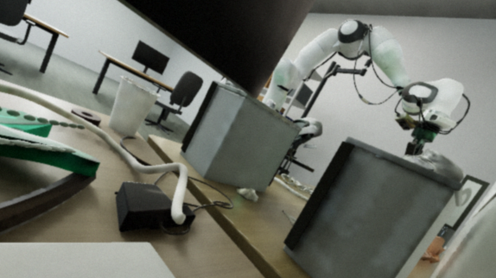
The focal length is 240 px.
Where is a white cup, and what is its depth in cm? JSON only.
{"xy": [134, 105], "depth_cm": 51.9}
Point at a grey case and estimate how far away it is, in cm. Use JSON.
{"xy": [238, 132], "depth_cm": 52.3}
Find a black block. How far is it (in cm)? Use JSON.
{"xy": [155, 210], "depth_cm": 26.0}
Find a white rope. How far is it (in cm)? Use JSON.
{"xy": [175, 213], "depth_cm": 26.2}
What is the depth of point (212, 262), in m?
0.267
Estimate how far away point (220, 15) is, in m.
0.240
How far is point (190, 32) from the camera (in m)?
0.230
